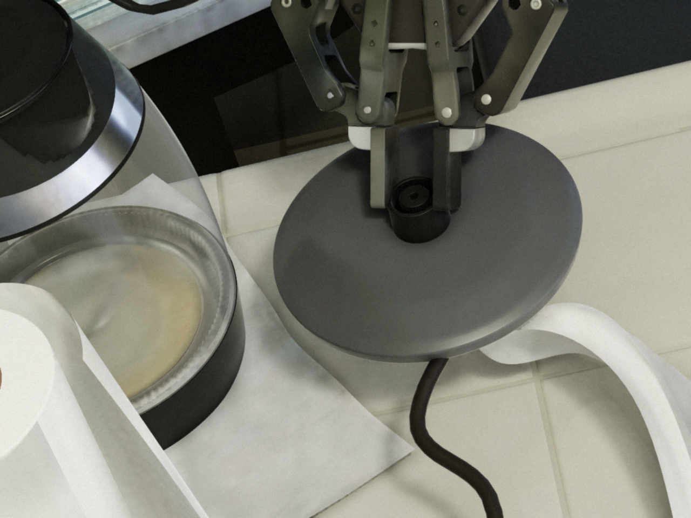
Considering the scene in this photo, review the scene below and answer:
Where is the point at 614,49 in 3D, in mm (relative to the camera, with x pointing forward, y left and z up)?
(1887, -262, 204)

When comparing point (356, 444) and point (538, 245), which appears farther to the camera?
point (356, 444)

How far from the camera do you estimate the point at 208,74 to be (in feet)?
5.421

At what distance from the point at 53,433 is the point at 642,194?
475 millimetres

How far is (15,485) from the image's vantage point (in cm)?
62.7

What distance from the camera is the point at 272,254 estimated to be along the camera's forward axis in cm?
106.2

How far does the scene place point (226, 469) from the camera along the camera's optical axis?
955mm

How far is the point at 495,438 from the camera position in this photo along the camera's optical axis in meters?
0.936

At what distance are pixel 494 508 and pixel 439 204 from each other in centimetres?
14.3

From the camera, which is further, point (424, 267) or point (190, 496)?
point (424, 267)

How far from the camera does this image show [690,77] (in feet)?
3.535

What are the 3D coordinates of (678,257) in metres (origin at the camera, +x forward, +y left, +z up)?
(0.991, -0.170, 0.001)

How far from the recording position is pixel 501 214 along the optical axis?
0.886 meters

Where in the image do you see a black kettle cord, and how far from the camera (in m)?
(418,411), 0.842 m

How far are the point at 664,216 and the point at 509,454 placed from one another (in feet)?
0.558

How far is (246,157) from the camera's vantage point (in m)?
2.576

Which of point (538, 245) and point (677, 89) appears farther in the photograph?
point (677, 89)

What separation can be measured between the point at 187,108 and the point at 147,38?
93 mm
